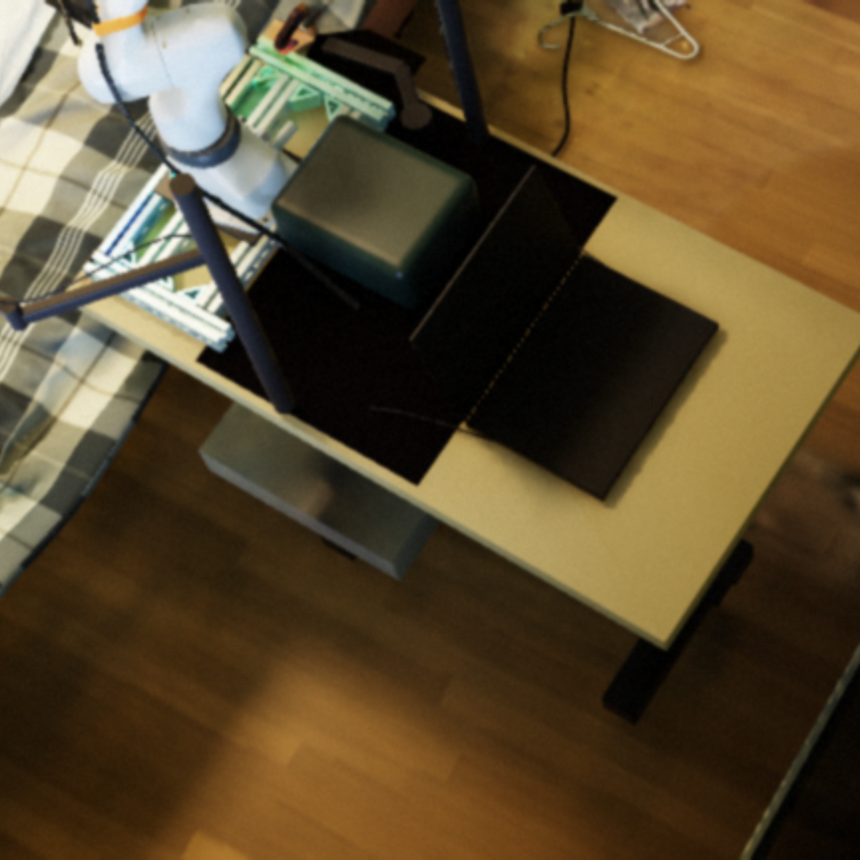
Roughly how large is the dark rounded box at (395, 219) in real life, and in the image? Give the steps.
Real span ≈ 28.5 cm
Endpoints: (297, 167), (457, 252)
Apparent span = √((457 − 297)² + (252 − 167)²) = 181 px
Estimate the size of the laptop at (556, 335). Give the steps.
Real span ≈ 38.9 cm
Endpoints: (459, 266), (664, 411)
Apparent span = √((664 − 459)² + (411 − 266)²) = 251 px
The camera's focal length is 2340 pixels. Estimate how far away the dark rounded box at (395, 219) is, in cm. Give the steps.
Depth = focal length × real span ÷ apparent span = 2340 × 28.5 ÷ 181 = 368.5 cm
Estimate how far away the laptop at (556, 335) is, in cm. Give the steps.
Depth = focal length × real span ÷ apparent span = 2340 × 38.9 ÷ 251 = 362.7 cm
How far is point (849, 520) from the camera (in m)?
4.228
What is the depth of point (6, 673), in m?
4.315
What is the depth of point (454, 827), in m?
4.086
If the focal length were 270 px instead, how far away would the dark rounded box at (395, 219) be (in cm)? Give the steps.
Depth = focal length × real span ÷ apparent span = 270 × 28.5 ÷ 181 = 42.5 cm
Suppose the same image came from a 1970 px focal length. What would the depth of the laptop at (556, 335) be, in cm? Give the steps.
Depth = focal length × real span ÷ apparent span = 1970 × 38.9 ÷ 251 = 305.3 cm
